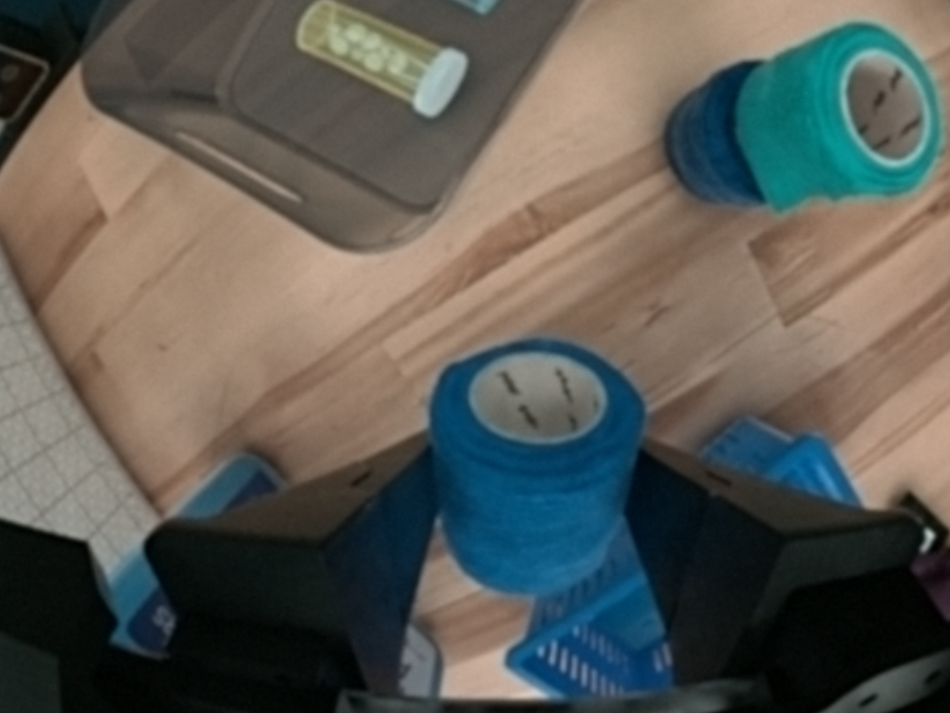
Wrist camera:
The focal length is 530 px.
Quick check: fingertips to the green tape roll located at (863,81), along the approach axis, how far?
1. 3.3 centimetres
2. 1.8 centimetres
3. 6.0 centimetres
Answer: 2.
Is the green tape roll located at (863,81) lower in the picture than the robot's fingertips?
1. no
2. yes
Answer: 1.
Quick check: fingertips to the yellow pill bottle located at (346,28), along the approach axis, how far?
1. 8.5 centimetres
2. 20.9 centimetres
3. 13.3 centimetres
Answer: 1.
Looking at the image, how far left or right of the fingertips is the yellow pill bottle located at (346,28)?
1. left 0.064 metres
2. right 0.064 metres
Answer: 1.
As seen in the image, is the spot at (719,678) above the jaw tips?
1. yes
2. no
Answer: 2.
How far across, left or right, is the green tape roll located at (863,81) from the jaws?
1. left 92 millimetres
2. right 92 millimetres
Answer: 2.
